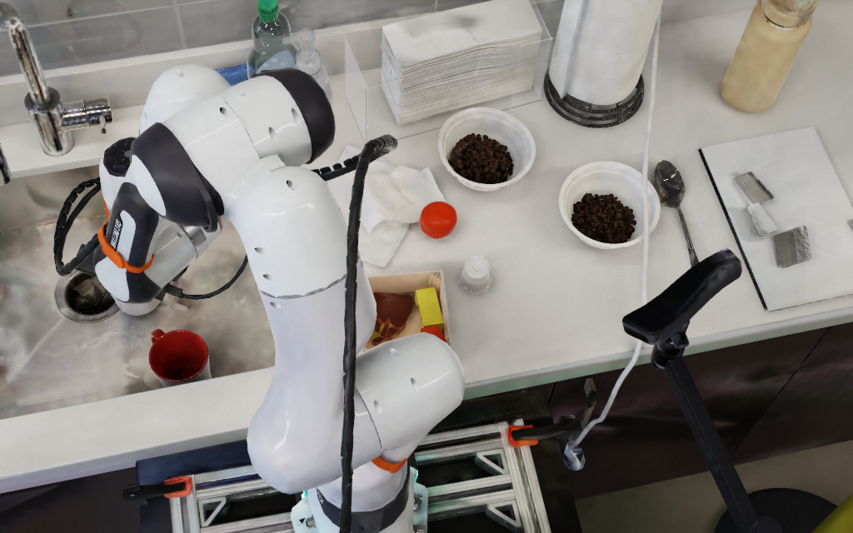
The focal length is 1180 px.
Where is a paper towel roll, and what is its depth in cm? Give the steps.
Location: (608, 66)
Opposite edges: (556, 36), (645, 57)
Span in the image = sqrt((645 - 556)^2 + (57 - 36)^2) = 91 px
Actual span: about 14.3 cm
Distance from the camera = focal length * actual span / span in the image = 1180 * 14.3 / 91 = 185.4 cm
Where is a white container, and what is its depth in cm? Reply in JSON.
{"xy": [521, 155], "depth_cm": 186.3}
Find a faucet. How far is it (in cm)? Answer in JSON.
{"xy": [36, 75], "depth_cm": 171.2}
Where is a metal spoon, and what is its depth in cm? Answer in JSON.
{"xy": [667, 174], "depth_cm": 187.9}
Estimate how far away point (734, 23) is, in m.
2.05
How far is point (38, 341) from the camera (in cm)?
189.6
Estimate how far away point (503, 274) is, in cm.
179.0
